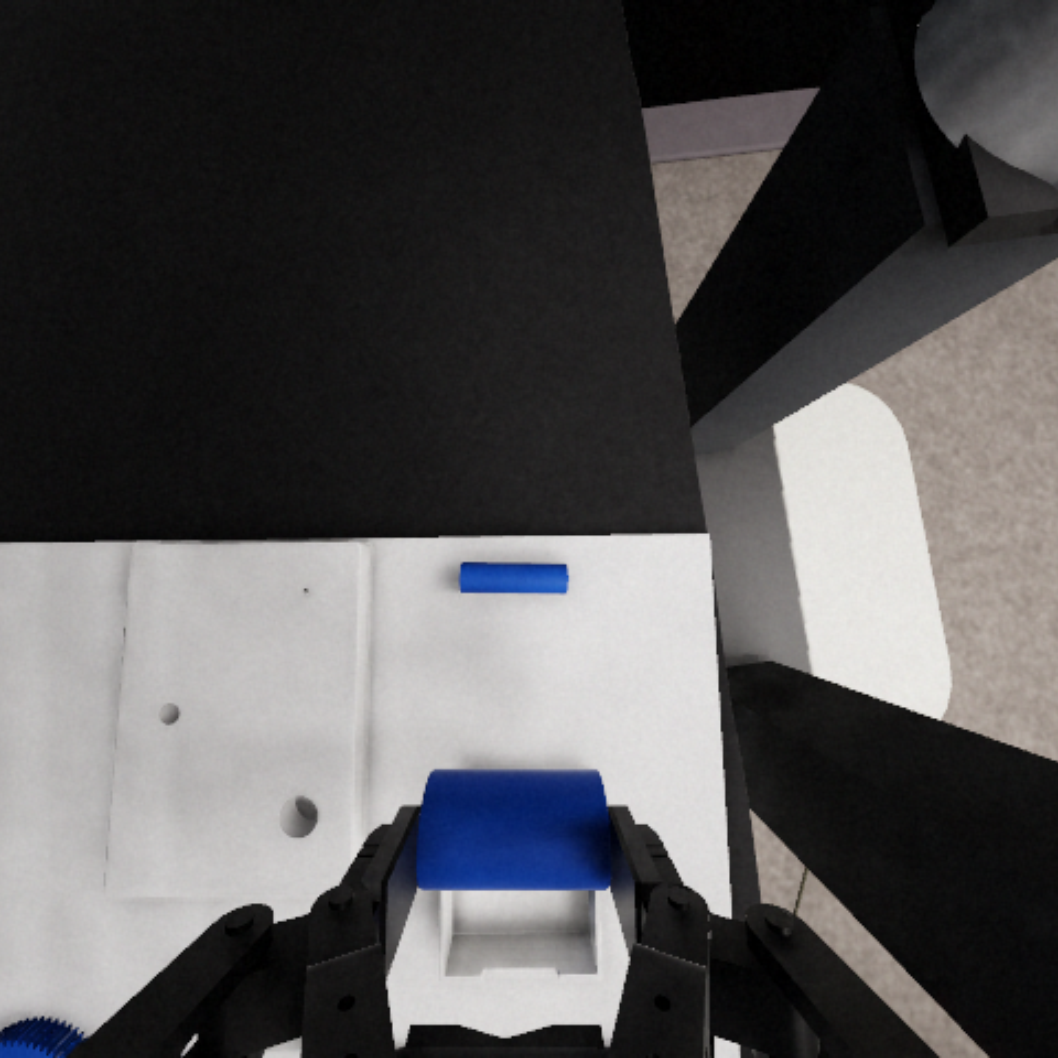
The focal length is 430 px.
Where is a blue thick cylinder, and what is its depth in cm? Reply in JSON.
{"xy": [536, 840], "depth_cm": 12.6}
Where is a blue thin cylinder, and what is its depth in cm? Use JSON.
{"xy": [503, 571], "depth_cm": 19.4}
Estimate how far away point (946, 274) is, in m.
0.29
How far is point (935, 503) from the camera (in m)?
1.04
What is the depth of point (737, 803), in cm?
20.3
